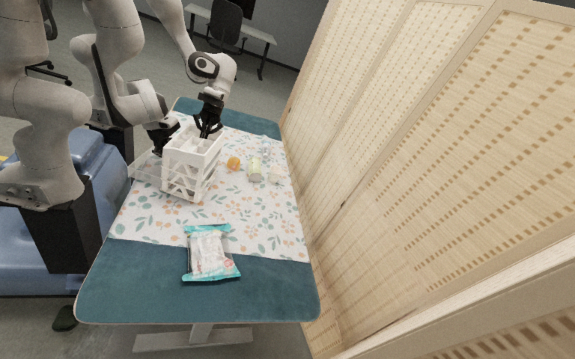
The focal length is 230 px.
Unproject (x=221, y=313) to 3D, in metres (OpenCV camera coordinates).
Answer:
(-0.198, 0.399, 0.698)

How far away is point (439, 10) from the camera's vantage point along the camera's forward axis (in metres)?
0.858

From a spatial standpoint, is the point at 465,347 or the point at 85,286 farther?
the point at 85,286

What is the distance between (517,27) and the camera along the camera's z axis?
0.610 m

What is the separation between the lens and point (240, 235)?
925 mm

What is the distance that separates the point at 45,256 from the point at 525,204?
5.203ft

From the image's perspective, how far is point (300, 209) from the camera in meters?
1.669

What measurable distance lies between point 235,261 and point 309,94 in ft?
3.970

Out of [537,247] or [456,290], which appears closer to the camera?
[537,247]

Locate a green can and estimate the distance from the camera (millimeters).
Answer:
[254,169], 1170 millimeters

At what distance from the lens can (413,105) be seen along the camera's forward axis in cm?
84.6

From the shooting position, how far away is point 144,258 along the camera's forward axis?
73.5cm

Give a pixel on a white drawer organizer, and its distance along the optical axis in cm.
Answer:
(189, 164), 84.9 cm

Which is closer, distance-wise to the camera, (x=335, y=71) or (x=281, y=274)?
(x=281, y=274)

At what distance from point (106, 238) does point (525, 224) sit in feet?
3.892

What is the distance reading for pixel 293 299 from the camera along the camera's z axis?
2.653 ft

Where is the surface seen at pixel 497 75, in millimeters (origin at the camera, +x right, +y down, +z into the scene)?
(578, -288, 644)

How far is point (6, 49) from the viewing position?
49.5 cm

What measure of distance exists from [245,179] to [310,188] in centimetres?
55.3
